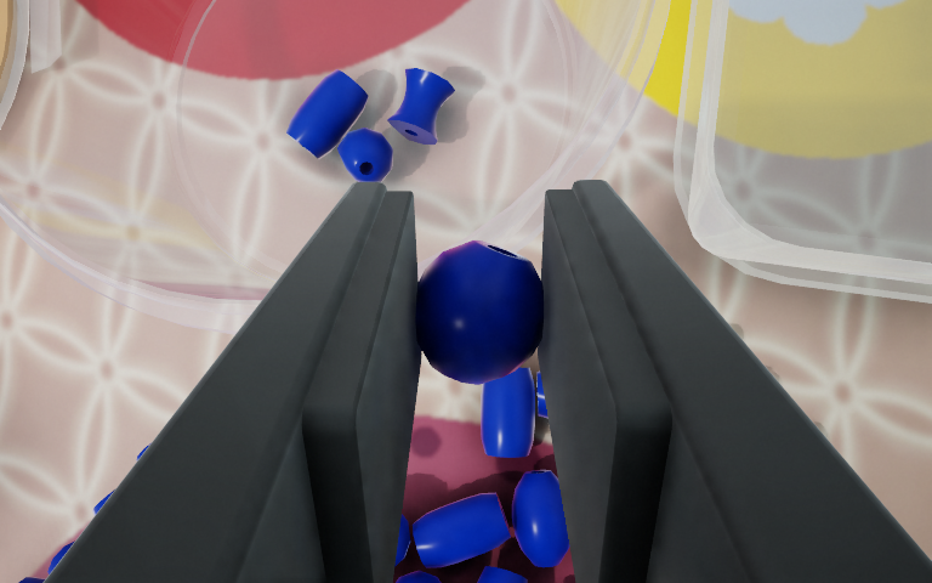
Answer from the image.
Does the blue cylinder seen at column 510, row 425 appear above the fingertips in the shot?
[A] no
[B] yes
A
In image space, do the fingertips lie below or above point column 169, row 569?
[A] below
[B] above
B
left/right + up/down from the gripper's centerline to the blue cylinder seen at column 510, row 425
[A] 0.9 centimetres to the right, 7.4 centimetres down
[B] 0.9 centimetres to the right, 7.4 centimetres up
A
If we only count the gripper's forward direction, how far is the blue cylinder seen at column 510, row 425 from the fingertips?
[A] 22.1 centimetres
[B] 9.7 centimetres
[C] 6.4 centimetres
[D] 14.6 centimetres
C
